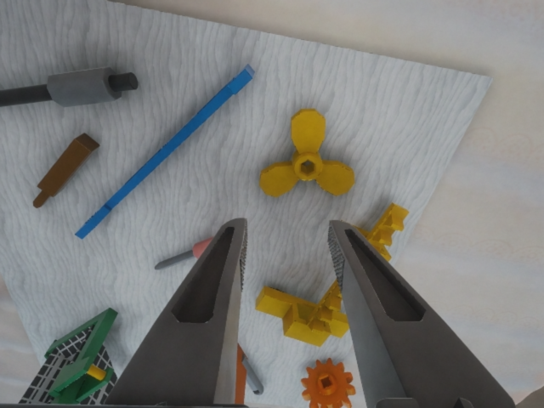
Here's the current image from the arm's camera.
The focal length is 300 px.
Q: find the forward offset of the propeller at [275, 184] from the fingertips along the tool axis
Reply in plain English.
A: Counting only the direction the gripper points, the propeller is ahead of the jaw tips by 8.4 centimetres.
Q: Determine whether the spot at [345, 111] is within 4.6 centimetres of the end-effector fingertips. Yes or no?
A: No.
Q: For the next grasp on the pinion, shift left or shift right? Reply in plain English.
A: Aligning the TCP with the pinion requires a shift to the right.
Q: Robot hand: nearer to the long thin blue bar or to the yellow toy ship component @ [290, 308]? Reply in plain English.
A: Out of the long thin blue bar and the yellow toy ship component @ [290, 308], the TCP is closer to the long thin blue bar.
